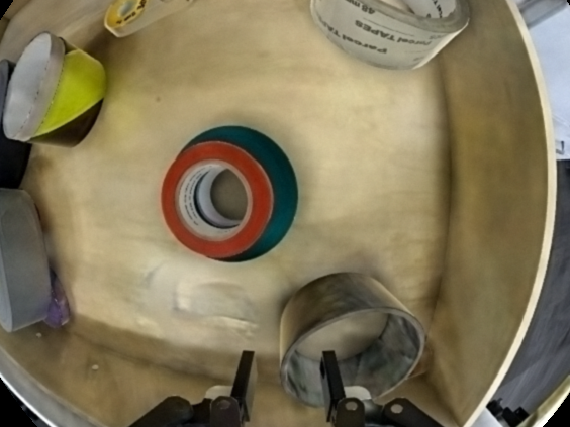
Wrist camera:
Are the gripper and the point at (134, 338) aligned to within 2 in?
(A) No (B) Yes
A
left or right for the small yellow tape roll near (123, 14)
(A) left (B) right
A
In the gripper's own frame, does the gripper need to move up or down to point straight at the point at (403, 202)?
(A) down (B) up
B
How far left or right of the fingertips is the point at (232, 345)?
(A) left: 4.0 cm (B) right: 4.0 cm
A
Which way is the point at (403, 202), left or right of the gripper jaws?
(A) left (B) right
B
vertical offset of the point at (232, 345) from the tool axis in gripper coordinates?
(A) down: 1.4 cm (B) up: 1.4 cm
A
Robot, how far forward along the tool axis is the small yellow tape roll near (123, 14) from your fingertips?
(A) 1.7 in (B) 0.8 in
B
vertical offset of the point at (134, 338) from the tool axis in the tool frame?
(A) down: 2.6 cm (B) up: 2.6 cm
A
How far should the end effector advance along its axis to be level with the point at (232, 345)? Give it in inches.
1.2 in
